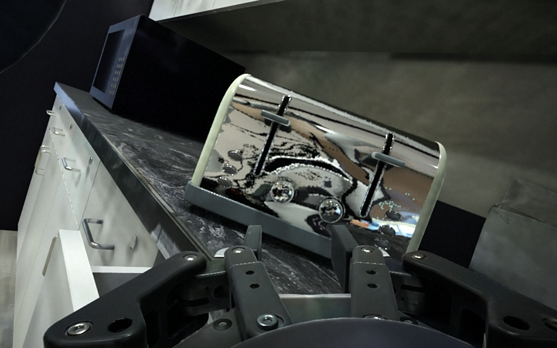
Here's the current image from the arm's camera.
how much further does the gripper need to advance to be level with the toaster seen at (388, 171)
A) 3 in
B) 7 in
B
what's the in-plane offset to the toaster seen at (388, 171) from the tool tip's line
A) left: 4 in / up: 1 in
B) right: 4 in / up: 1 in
B
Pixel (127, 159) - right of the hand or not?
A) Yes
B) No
B
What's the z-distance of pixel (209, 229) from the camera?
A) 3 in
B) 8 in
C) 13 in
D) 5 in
C
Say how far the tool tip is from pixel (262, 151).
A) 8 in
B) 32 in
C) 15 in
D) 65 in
A
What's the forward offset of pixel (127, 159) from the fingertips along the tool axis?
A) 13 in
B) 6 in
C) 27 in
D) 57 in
A
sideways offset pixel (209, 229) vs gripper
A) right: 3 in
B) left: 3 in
B
